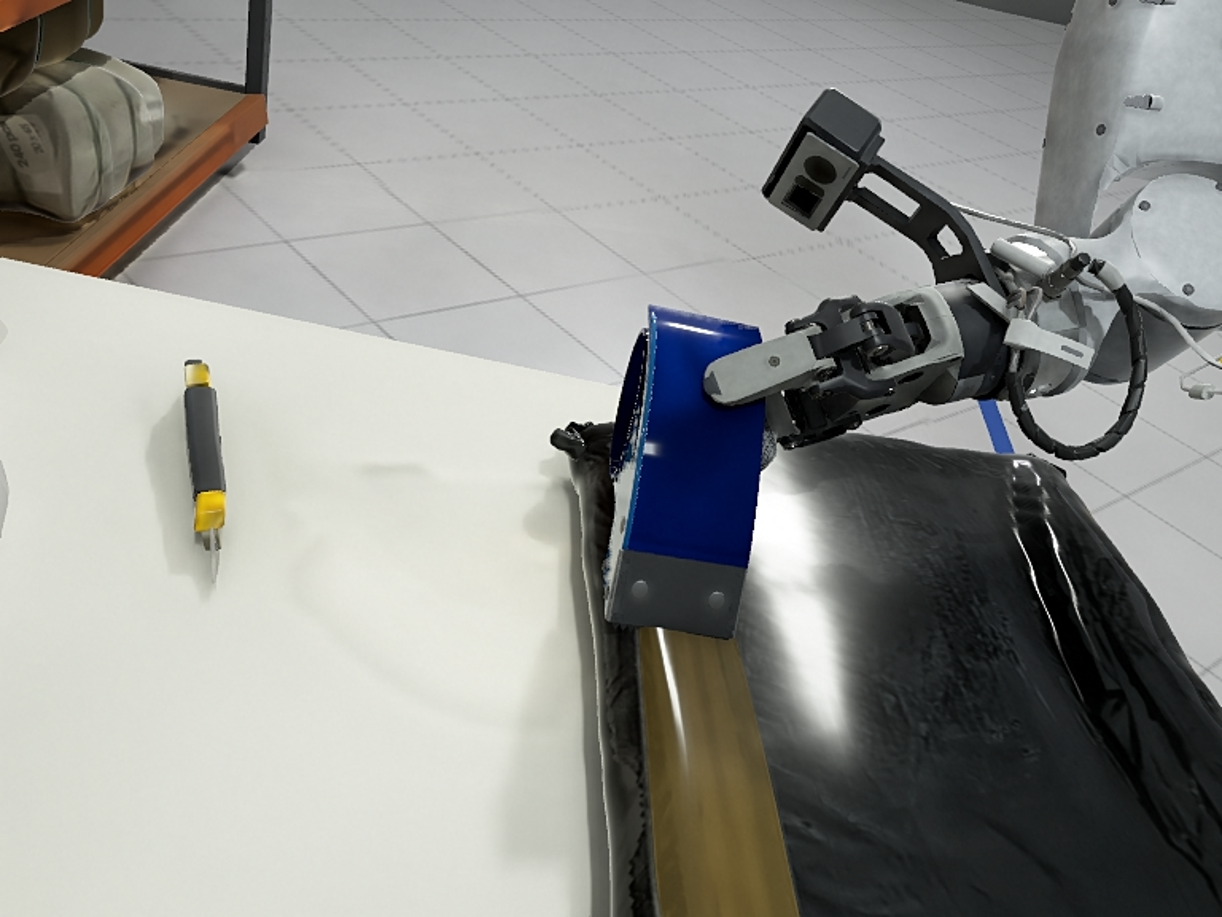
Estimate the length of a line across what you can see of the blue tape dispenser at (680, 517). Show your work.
Physical size: about 14.7 cm
Edges: (671, 630), (698, 313)
Size in pixels = sqrt((698 - 671)^2 + (630 - 313)^2) = 318 px
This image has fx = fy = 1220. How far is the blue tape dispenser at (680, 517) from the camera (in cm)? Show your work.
Distance from the camera = focal length * physical size / size in pixels = 1220 * 14.7 / 318 = 56.4 cm
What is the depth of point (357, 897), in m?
0.45
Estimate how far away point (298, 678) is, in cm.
53.0
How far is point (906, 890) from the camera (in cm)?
43.1
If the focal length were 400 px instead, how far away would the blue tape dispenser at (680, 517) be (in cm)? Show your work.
Distance from the camera = focal length * physical size / size in pixels = 400 * 14.7 / 318 = 18.5 cm
